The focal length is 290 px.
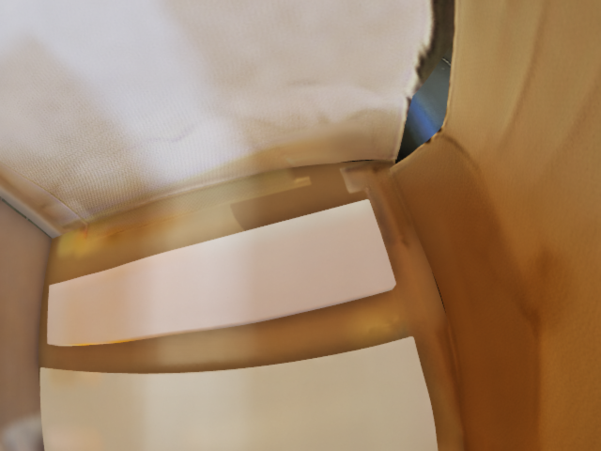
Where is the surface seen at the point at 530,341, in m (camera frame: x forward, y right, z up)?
(0.087, 0.092, -0.047)

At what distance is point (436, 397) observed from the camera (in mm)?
123

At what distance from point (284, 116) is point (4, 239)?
0.24 metres

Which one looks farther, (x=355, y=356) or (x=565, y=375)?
(x=355, y=356)

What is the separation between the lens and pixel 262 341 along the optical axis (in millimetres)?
150

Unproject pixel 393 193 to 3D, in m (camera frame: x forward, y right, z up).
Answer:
(0.174, 0.057, 0.020)

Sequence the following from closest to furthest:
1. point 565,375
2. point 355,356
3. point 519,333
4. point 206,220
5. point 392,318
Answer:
point 565,375 < point 519,333 < point 355,356 < point 392,318 < point 206,220

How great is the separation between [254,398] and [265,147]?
5.64 inches

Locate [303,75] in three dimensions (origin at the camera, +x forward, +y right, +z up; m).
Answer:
(0.138, 0.002, 0.077)

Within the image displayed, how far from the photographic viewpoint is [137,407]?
4.87 inches

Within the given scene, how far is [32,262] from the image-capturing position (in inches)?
7.10

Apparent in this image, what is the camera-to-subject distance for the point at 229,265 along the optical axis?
15.7cm

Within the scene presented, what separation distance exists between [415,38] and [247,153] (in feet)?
0.40

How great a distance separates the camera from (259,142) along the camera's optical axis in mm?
177

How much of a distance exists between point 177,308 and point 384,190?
0.463ft

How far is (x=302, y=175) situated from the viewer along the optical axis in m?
0.19

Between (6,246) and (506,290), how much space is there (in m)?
0.33

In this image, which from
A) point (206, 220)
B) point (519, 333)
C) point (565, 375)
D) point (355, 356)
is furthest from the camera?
point (206, 220)

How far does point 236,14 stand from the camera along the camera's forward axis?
3.93 inches

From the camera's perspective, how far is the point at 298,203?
0.18 meters

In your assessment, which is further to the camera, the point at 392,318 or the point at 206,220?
the point at 206,220

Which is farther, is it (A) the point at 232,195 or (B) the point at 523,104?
(A) the point at 232,195

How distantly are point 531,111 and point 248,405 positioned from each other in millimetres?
166
